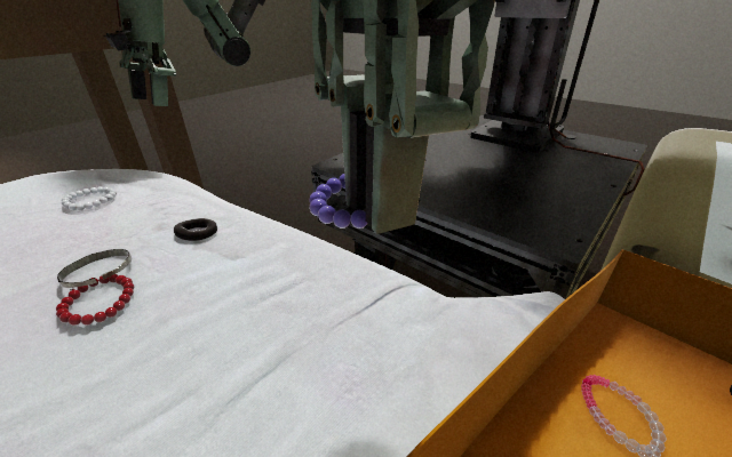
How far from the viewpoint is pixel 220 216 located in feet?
1.56

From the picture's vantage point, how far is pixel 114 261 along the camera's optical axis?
383 mm

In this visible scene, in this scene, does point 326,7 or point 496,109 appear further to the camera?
point 496,109

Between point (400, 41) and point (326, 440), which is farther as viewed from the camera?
point (326, 440)

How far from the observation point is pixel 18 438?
22.9 cm

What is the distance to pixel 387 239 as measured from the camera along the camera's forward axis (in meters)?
0.70

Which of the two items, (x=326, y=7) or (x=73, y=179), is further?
(x=73, y=179)

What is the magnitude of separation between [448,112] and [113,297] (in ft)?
1.16

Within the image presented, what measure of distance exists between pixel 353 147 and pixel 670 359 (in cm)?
32.7

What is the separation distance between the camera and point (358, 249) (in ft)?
2.88

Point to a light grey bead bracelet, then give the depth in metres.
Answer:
[95,190], 0.534 metres

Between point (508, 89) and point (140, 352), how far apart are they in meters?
0.89

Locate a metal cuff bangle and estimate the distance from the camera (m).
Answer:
(105,255), 0.387 m

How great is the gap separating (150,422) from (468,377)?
0.733ft

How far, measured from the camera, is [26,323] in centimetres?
31.0

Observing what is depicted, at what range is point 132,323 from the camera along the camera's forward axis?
1.020 ft

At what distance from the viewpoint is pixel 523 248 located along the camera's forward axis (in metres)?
0.52

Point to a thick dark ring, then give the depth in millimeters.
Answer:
(182, 230), 415 millimeters

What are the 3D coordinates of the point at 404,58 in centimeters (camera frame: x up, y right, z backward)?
(5.2, 1.2, -11.0)

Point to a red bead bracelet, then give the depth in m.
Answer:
[129,286], 0.336 m

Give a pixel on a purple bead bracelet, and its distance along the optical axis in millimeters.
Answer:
[343,221], 182 millimeters

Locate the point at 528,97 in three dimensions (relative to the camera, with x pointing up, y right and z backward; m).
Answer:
(0.306, 0.381, -0.838)
